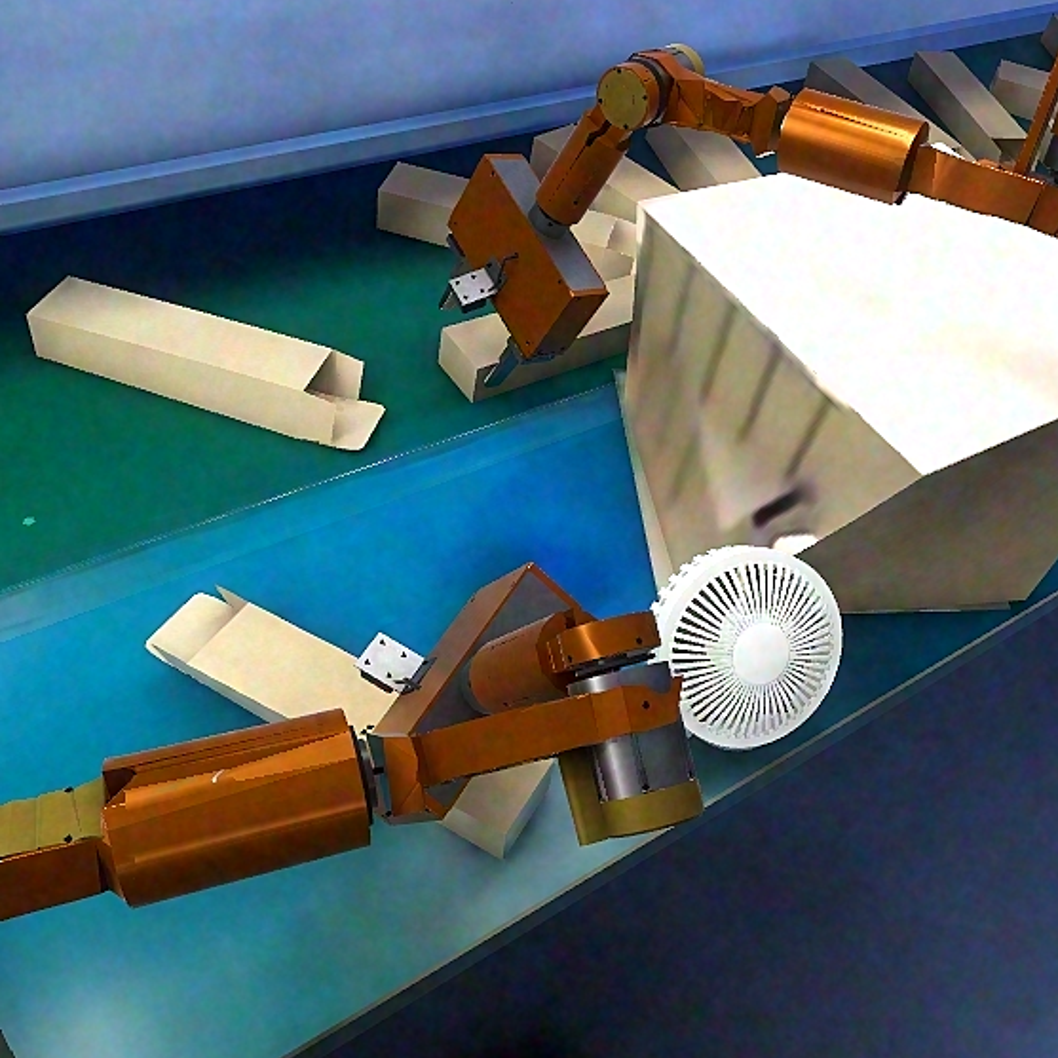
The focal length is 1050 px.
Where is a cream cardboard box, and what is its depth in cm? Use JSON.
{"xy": [130, 340], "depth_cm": 94.5}
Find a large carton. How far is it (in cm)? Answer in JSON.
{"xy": [707, 399], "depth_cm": 87.1}
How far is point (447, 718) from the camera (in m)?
0.58
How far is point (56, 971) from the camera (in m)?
0.64
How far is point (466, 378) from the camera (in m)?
1.02
